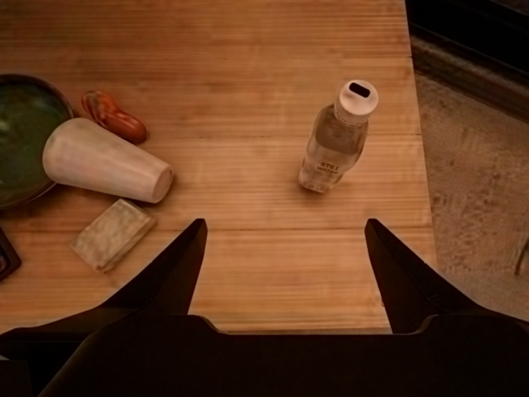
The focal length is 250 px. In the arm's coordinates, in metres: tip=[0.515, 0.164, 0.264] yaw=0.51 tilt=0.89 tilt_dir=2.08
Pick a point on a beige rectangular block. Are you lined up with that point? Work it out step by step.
Beige rectangular block: at (113, 238)
Spot straight below the gripper: (281, 239)
Error right in the image ≈ -0.241 m
Error up in the image ≈ 0.001 m
Image right, in the arm's axes = (cos(yaw), sin(yaw)) = (cos(0.51), sin(0.51)) = (0.873, 0.488)
Image up, in the arm's axes = (-sin(yaw), cos(yaw)) = (-0.488, 0.873)
Move = error right * image right + error up * image up = -0.241 * (0.873, 0.488) + 0.001 * (-0.488, 0.873) = (-0.211, -0.117) m
Target = tip + move = (0.515, 0.164) + (-0.211, -0.117) = (0.304, 0.047) m
Distance to move = sqrt((-0.211)^2 + (-0.117)^2) = 0.241 m
Lined up (within 0.02 m)? 0.241 >= 0.02, so no
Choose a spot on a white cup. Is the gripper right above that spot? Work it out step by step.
White cup: at (145, 177)
Spot straight below the gripper: (281, 239)
Error right in the image ≈ -0.183 m
Error up in the image ≈ 0.081 m
Image right, in the arm's axes = (cos(yaw), sin(yaw)) = (cos(0.51), sin(0.51)) = (0.873, 0.488)
Image up, in the arm's axes = (-sin(yaw), cos(yaw)) = (-0.488, 0.873)
Move = error right * image right + error up * image up = -0.183 * (0.873, 0.488) + 0.081 * (-0.488, 0.873) = (-0.199, -0.019) m
Target = tip + move = (0.515, 0.164) + (-0.199, -0.019) = (0.316, 0.145) m
Distance to move = sqrt((-0.199)^2 + (-0.019)^2) = 0.200 m
Lined up (within 0.02 m)? 0.200 >= 0.02, so no
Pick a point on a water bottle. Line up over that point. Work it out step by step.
Water bottle: at (332, 140)
Spot straight below the gripper: (281, 239)
Error right in the image ≈ 0.045 m
Error up in the image ≈ 0.085 m
Image right, in the arm's axes = (cos(yaw), sin(yaw)) = (cos(0.51), sin(0.51)) = (0.873, 0.488)
Image up, in the arm's axes = (-sin(yaw), cos(yaw)) = (-0.488, 0.873)
Move = error right * image right + error up * image up = 0.045 * (0.873, 0.488) + 0.085 * (-0.488, 0.873) = (-0.002, 0.096) m
Target = tip + move = (0.515, 0.164) + (-0.002, 0.096) = (0.513, 0.260) m
Distance to move = sqrt((-0.002)^2 + 0.096^2) = 0.096 m
Already lined up (within 0.02 m)? 0.096 >= 0.02, so no
